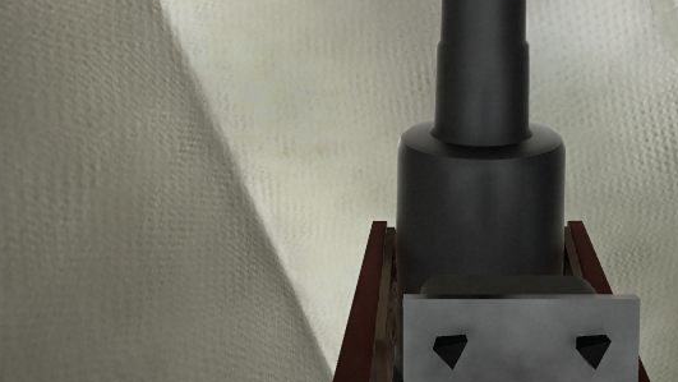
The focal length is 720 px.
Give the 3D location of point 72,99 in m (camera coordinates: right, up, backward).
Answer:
(-0.073, 0.026, -0.211)

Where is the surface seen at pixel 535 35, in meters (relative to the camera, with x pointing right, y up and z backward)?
(0.068, 0.054, -0.240)

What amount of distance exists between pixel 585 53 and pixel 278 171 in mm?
123

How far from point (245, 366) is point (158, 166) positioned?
0.07 metres

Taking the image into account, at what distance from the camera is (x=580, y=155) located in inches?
10.02

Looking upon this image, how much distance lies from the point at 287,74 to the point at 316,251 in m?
0.07

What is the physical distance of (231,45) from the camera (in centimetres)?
26.5

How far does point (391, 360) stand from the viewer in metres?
0.15

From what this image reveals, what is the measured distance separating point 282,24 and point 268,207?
2.88 inches

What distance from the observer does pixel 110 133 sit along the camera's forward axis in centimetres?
22.2

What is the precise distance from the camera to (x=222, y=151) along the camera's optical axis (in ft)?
0.91

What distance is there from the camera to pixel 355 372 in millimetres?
131

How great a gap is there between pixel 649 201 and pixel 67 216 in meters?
0.20

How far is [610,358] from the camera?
3.12 inches

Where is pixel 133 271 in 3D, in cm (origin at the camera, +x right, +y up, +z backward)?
(-5.8, -2.3, -21.7)

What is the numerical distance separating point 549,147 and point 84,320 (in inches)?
4.99

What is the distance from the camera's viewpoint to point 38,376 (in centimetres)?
17.9

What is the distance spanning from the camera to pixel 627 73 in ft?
0.78
